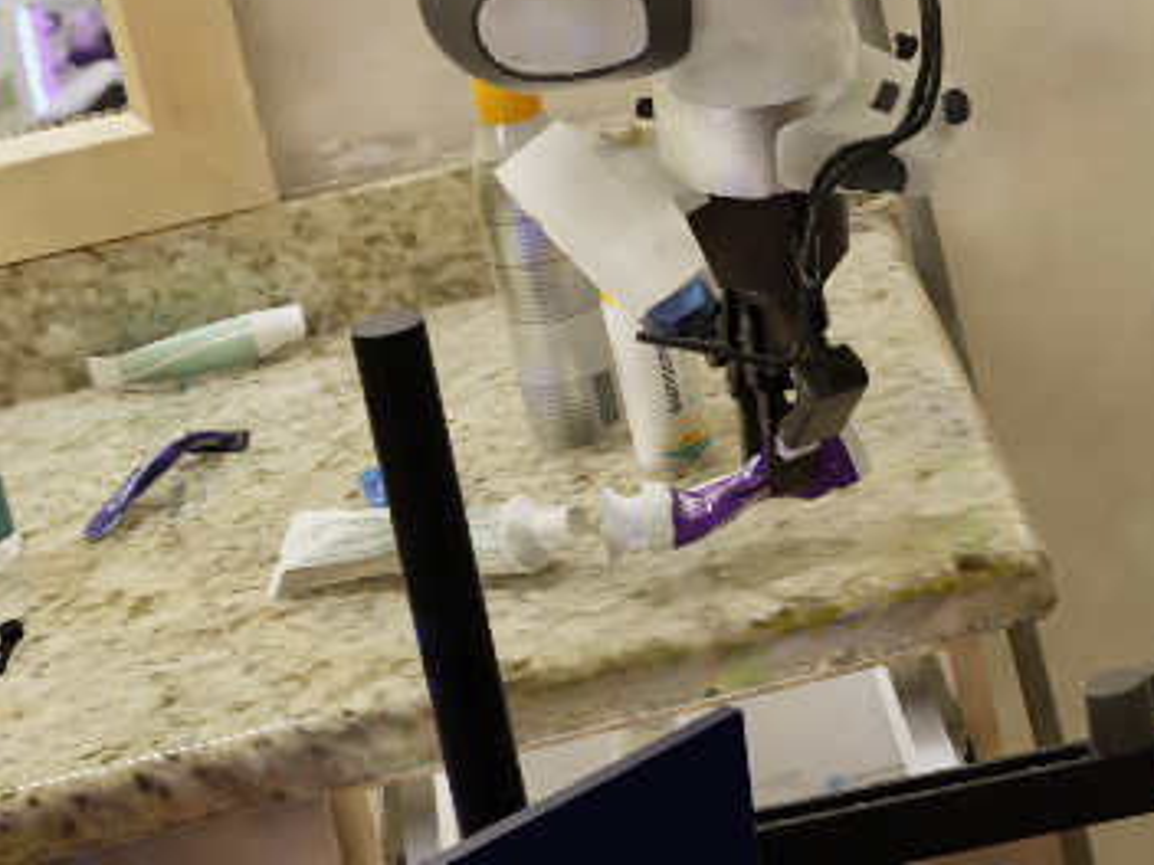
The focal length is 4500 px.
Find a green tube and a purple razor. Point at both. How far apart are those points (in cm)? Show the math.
Green tube: at (290, 322), depth ≈ 245.7 cm
Purple razor: at (218, 437), depth ≈ 231.9 cm
Gap across the image ≈ 5.9 cm
Depth gap = 245.7 - 231.9 = 13.8 cm
Straight-line distance = √(gap across the image² + depth gap²) = √(5.9² + 13.8²) = 15.0 cm
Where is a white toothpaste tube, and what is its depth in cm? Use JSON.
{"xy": [319, 555], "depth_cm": 210.4}
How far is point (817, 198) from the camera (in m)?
1.852
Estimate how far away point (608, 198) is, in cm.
191.0
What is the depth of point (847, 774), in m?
2.112
